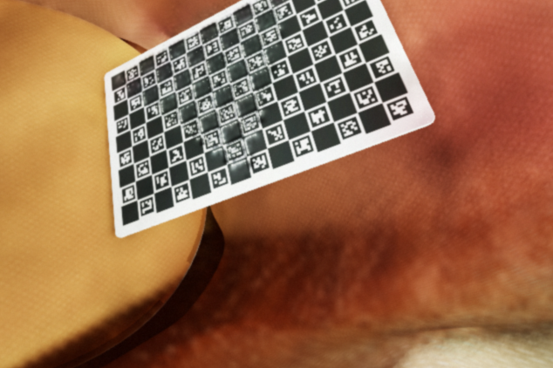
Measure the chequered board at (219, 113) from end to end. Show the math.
Actual size ~ 29.8 cm
Endpoints: (110, 165), (395, 31)
Size in the image = sqrt((395 - 110)**2 + (165 - 31)**2) = 315 px
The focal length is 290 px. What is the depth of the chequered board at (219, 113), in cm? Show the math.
Distance = focal length * actual size / size in the image = 290 * 29.8 / 315 = 27.4 cm
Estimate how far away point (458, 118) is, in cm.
22.0
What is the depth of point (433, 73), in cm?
23.1
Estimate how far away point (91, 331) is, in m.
0.259
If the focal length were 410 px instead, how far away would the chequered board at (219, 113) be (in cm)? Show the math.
Distance = focal length * actual size / size in the image = 410 * 29.8 / 315 = 38.8 cm
